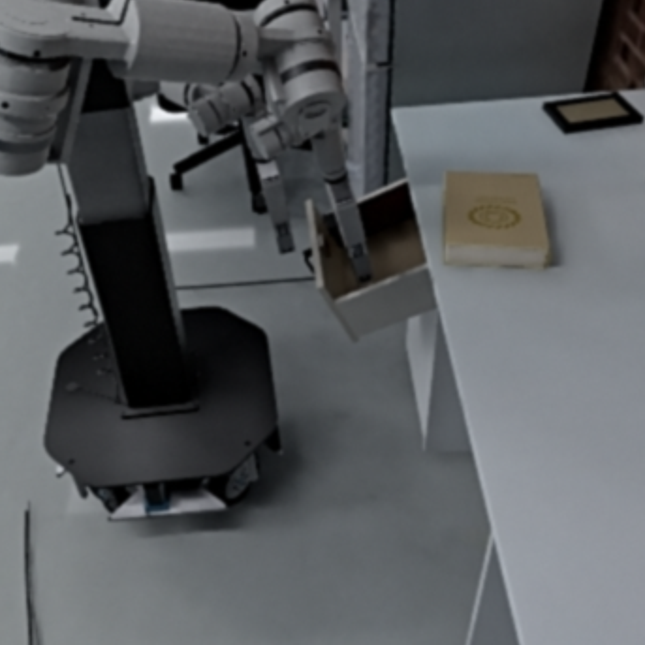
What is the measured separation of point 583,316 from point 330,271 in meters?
0.600

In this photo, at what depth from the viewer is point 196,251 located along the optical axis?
2.507m

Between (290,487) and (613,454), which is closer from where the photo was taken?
(613,454)

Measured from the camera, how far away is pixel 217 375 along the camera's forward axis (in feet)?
5.759

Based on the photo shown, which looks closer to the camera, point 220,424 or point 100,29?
point 100,29

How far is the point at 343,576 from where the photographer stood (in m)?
1.678

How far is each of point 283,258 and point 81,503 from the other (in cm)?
103.2

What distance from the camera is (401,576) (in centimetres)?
168.0

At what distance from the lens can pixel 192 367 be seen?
175.7cm

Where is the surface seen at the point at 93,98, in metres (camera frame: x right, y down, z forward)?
(-0.345, -0.335, 1.085)

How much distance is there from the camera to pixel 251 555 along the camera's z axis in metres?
1.708

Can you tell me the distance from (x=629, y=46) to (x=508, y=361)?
3.885ft

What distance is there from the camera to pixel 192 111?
1.342m

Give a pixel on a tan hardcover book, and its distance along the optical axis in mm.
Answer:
(480,232), 1272 mm

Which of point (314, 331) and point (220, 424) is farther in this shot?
point (314, 331)

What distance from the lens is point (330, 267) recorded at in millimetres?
1668

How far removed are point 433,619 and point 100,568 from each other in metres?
0.719

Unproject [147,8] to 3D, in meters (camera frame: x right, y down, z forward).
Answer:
(-0.189, -0.338, 0.784)
